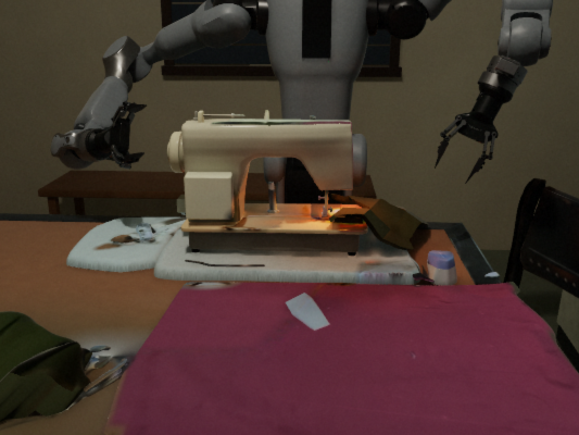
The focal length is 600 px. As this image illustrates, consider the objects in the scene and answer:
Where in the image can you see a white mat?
(109,253)

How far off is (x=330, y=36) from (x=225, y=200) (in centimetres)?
52.5

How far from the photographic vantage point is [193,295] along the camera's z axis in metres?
1.106

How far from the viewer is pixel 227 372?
0.864 metres

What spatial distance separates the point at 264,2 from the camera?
1484 millimetres

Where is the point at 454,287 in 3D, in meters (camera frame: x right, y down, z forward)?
(0.311, 0.132, 1.140)

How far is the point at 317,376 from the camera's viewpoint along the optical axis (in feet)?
2.804

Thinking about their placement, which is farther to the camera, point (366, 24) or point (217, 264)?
point (366, 24)

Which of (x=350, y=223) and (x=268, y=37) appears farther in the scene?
(x=268, y=37)

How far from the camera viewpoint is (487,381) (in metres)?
0.846

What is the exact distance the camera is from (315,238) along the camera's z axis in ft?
4.009

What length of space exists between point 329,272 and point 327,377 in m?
0.344

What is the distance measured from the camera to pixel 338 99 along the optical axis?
1.511 metres

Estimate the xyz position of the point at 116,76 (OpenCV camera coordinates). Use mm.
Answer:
(-460, -375, 1606)

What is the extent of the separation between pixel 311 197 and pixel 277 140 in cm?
45.7

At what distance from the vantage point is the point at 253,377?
85.1 cm

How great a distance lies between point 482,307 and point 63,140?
992mm

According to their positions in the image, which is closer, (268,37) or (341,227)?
(341,227)
